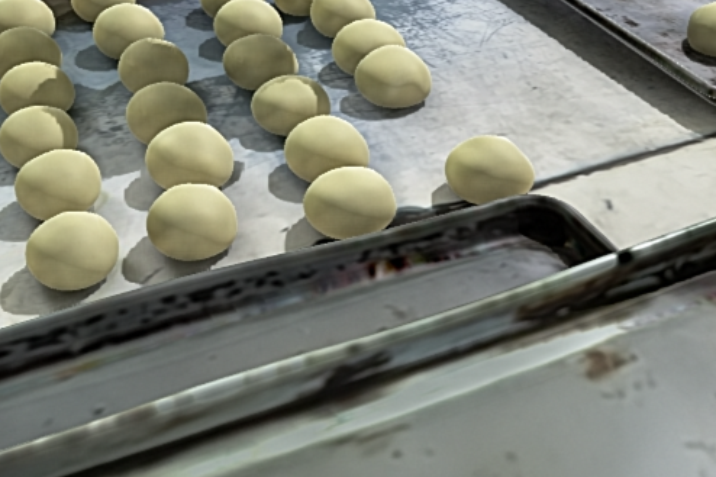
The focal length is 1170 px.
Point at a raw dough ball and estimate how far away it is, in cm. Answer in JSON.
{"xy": [392, 65], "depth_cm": 91.1}
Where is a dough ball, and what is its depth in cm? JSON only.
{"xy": [76, 247], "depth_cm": 71.7}
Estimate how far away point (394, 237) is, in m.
0.73
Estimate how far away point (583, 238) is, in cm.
72.3
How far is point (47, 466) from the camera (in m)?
0.54
